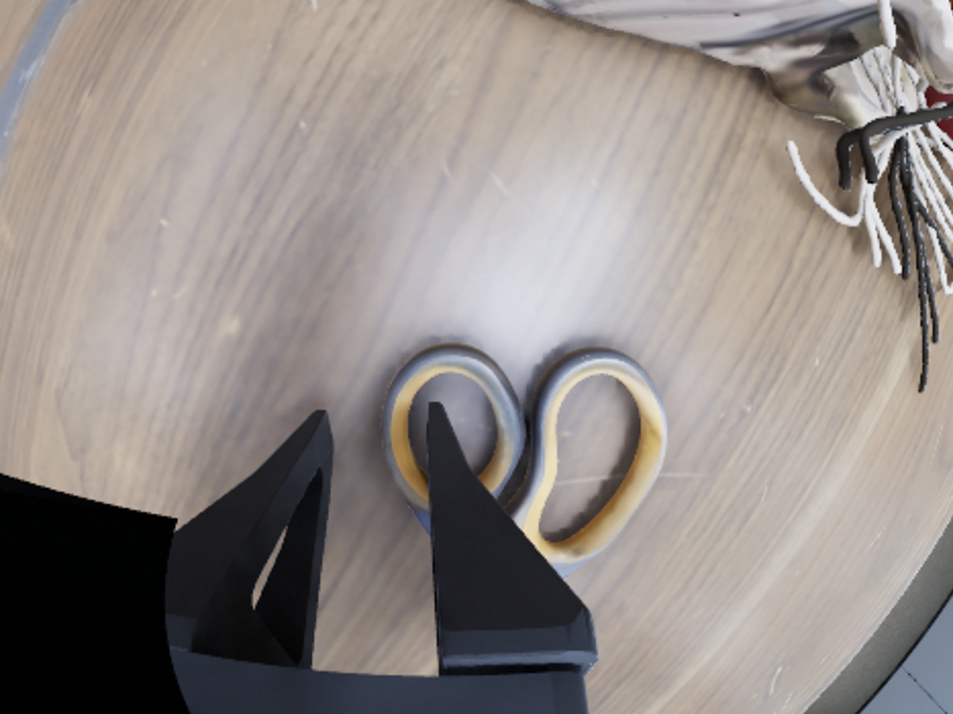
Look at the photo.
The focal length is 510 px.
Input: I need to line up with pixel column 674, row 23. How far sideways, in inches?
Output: Looks like 3.1 in right.
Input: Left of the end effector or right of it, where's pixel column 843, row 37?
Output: Right for pixel column 843, row 37.
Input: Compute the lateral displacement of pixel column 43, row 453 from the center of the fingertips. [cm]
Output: From here, 13.9 cm left.
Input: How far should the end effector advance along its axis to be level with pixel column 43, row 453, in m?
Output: It's 0.006 m.
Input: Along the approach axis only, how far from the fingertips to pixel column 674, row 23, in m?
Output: 0.046 m.
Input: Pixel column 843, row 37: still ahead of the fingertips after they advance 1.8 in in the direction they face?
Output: no
